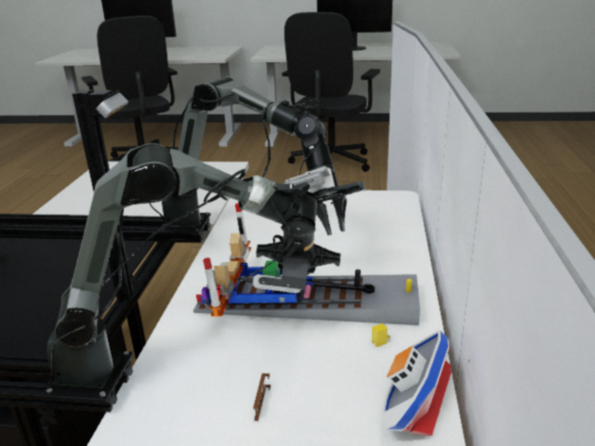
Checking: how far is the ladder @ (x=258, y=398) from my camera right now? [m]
around 0.917 m
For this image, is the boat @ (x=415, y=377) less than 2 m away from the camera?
yes
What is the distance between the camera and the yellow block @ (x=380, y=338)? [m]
around 1.064 m
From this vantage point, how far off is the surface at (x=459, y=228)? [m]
around 1.079 m
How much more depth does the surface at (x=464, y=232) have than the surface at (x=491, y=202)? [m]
around 0.208 m
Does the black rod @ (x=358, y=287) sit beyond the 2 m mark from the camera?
no
